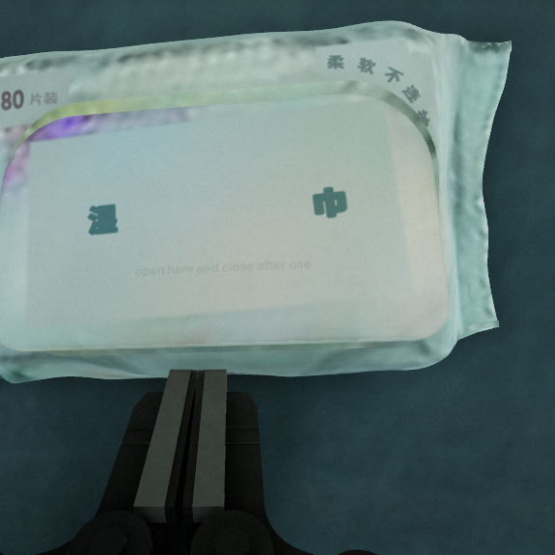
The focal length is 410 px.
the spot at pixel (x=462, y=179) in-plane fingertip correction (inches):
right 4, up 2
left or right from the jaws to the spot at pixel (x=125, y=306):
left
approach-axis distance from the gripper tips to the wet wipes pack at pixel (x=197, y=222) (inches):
1
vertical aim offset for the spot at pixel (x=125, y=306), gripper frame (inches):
up 1
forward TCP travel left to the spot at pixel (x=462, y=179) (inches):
3
